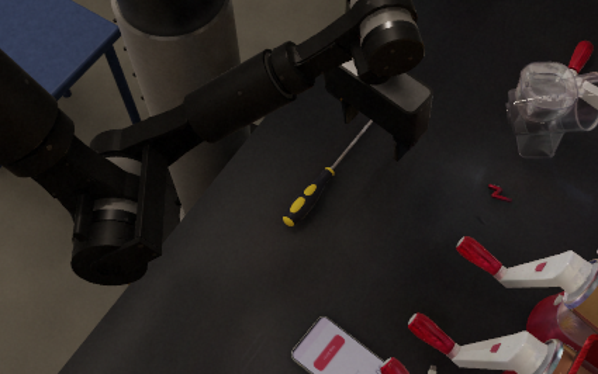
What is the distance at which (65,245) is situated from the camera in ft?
6.121

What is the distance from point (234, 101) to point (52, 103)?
17.0 centimetres

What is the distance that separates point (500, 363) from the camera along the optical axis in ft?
2.696

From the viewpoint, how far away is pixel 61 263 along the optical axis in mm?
1844

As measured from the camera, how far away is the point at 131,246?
0.738 meters

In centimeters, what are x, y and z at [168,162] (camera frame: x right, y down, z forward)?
(-14.3, -2.7, 83.5)

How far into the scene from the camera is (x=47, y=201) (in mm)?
1921

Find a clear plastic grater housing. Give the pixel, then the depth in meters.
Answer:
[560,107], 0.982 meters

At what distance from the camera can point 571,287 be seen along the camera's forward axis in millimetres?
841

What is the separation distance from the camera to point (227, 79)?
762mm

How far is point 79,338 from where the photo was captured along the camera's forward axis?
1.760m

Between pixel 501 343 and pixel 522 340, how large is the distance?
4.6 centimetres

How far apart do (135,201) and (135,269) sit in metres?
0.068

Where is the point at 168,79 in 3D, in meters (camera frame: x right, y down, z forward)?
(-0.204, -0.170, 1.192)
